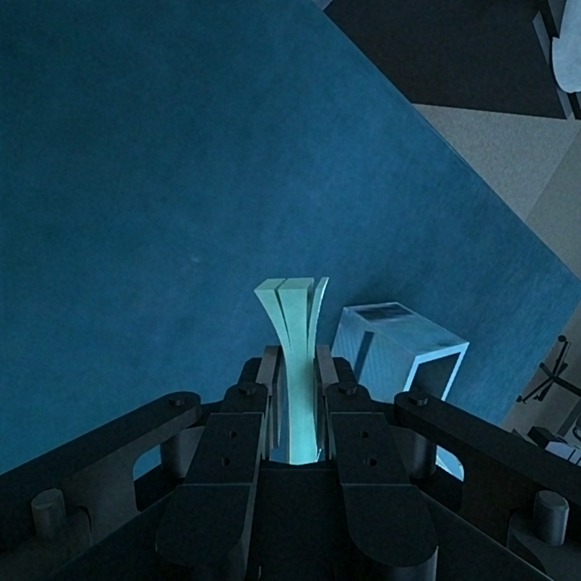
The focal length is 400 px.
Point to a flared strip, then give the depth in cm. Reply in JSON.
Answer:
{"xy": [275, 296], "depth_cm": 13.6}

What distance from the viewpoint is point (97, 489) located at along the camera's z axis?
8.3 cm

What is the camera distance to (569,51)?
1.128 ft

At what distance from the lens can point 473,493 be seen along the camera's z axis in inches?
3.42

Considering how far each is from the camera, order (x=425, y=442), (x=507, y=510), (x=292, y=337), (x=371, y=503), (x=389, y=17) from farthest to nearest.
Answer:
1. (x=389, y=17)
2. (x=292, y=337)
3. (x=425, y=442)
4. (x=507, y=510)
5. (x=371, y=503)

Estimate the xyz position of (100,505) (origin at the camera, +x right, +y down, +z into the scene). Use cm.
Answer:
(-4.0, 4.5, 8.4)

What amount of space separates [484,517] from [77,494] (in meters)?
0.085

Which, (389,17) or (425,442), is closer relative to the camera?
(425,442)

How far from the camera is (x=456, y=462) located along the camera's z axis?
0.341m

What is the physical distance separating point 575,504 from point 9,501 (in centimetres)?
10.0

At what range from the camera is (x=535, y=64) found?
1.214 feet

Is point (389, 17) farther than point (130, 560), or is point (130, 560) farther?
point (389, 17)

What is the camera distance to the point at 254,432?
0.083 m

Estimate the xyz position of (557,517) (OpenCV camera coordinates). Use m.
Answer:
(0.046, 0.039, 0.069)

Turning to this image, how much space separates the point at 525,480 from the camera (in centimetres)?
7.7

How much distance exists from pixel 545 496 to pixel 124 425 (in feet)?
0.292

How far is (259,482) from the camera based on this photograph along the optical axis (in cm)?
7.7

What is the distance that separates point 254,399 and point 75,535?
48 mm
